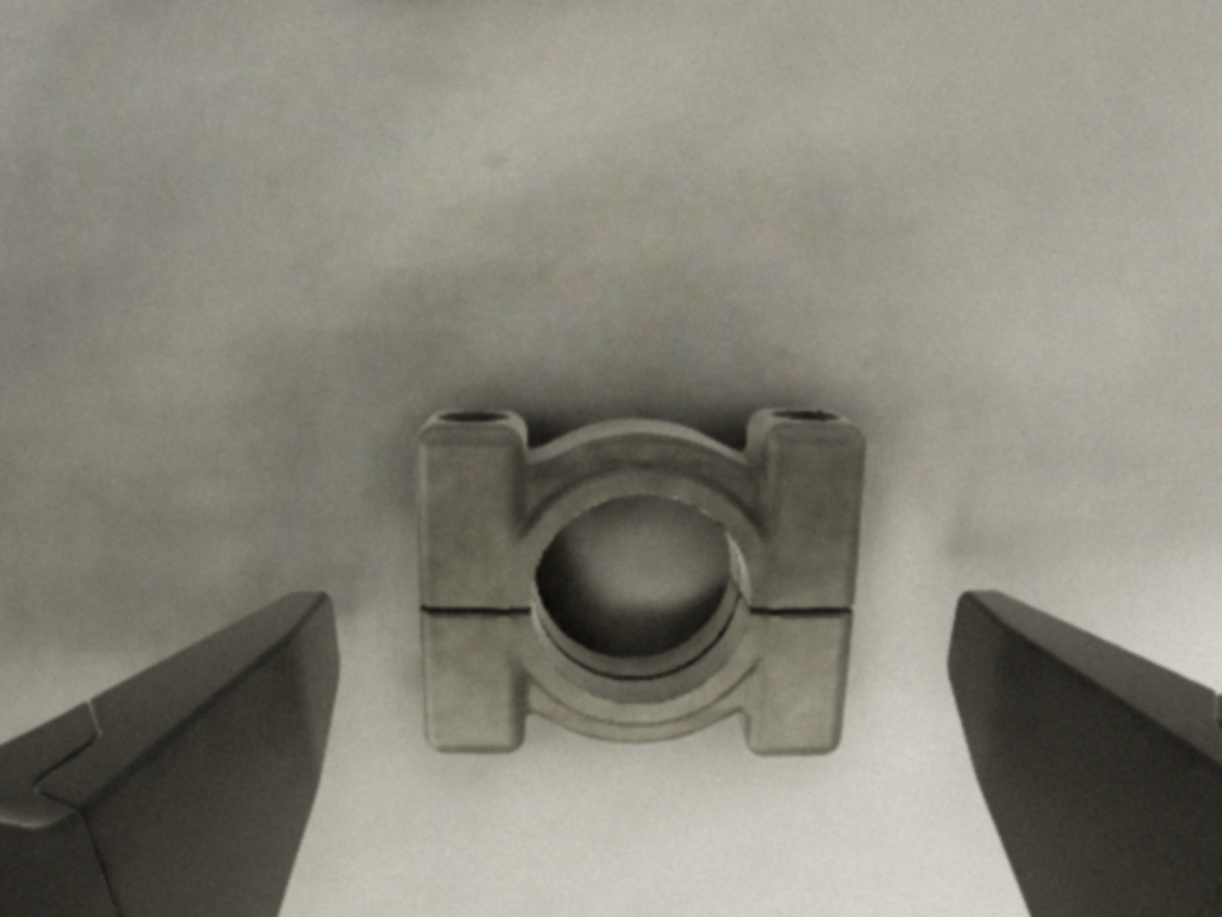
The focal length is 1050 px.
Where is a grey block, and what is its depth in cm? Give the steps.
Location: (482, 638)
Opposite edges: (417, 583), (855, 583)
Size in pixels = 855 - 417 = 438 px
Actual size: about 4.7 cm
Distance from the camera = focal length * actual size / size in pixels = 1050 * 4.7 / 438 = 11.3 cm
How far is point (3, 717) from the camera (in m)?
0.126
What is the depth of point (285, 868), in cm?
9.2
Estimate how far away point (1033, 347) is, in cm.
12.3
